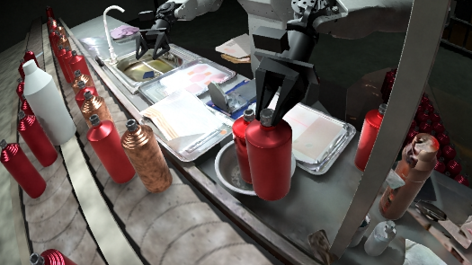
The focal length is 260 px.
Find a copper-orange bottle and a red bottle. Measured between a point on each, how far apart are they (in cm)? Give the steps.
Copper-orange bottle: pixel (389, 205), depth ≈ 53.9 cm
Red bottle: pixel (266, 155), depth ≈ 41.1 cm
Difference in the image plane ≈ 31.9 cm
Depth difference = 53.9 - 41.1 = 12.8 cm
Total distance = sqrt(difference in the image plane^2 + depth difference^2) = sqrt(31.9^2 + 12.8^2) = 34.4 cm
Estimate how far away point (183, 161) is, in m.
0.64
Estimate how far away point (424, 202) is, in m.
0.58
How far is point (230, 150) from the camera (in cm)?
70.6
